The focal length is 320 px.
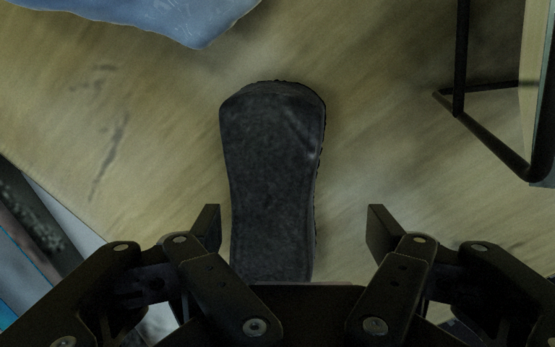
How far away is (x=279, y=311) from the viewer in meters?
0.083

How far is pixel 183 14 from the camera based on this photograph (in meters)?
0.121

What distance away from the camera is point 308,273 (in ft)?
0.621

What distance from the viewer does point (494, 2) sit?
0.145 m

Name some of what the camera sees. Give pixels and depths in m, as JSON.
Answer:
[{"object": "black holder", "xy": [548, 148], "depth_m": 0.063}, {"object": "black block", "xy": [267, 139], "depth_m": 0.157}]

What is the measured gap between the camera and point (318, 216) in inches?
8.10

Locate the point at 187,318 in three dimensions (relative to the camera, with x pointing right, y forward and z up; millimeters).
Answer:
(-27, 97, -43)

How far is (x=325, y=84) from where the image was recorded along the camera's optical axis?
6.74 inches

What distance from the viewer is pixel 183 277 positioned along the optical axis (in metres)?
0.094

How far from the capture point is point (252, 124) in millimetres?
155

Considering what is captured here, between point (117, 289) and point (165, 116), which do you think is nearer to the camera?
point (117, 289)

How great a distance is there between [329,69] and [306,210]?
7.5 cm

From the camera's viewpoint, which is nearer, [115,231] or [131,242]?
[131,242]

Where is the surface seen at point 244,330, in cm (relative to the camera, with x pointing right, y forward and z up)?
(-0.7, 6.8, -3.3)

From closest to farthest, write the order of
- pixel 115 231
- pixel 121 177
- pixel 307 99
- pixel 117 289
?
pixel 117 289, pixel 307 99, pixel 121 177, pixel 115 231

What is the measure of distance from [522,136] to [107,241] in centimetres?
27.5

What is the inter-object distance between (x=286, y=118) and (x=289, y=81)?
3.3 centimetres

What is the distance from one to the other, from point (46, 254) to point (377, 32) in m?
0.326
